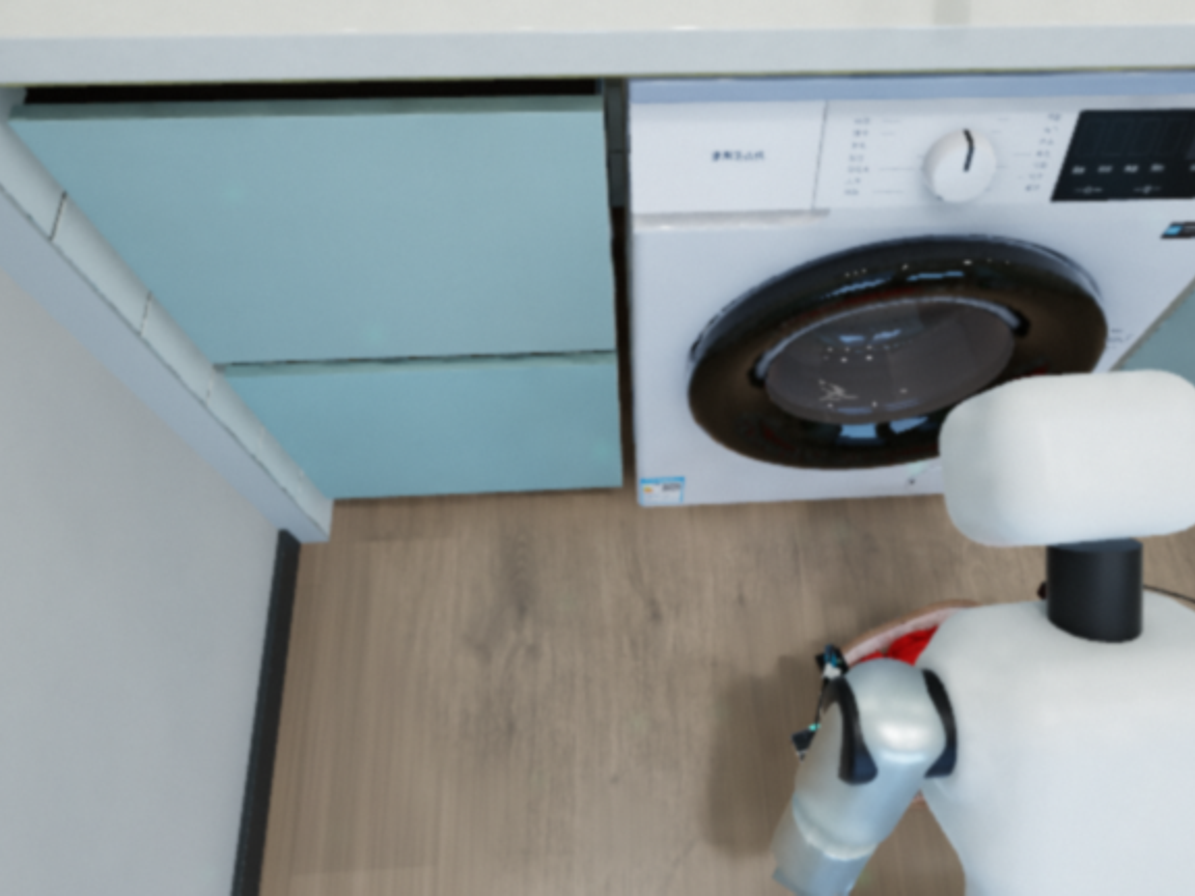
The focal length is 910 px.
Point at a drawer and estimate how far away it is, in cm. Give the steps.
Location: (351, 258)
Endpoints: (101, 233), (609, 225)
Apparent span = sqrt((609 - 101)^2 + (233 - 225)^2) = 508 px
True span ≈ 44.8 cm
Depth = focal length * true span / apparent span = 910 * 44.8 / 508 = 80.3 cm
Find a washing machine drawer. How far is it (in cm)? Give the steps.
Location: (673, 175)
Endpoints: (630, 157), (816, 155)
Apparent span = sqrt((816 - 630)^2 + (157 - 155)^2) = 186 px
True span ≈ 15.9 cm
Depth = focal length * true span / apparent span = 910 * 15.9 / 186 = 77.8 cm
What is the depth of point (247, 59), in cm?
62.6
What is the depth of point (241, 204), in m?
0.780
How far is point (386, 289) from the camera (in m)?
0.903
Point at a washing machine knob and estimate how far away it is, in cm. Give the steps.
Location: (959, 179)
Endpoints: (935, 142), (983, 189)
Apparent span = sqrt((983 - 935)^2 + (189 - 142)^2) = 67 px
True span ≈ 5.8 cm
Depth = focal length * true span / apparent span = 910 * 5.8 / 67 = 78.8 cm
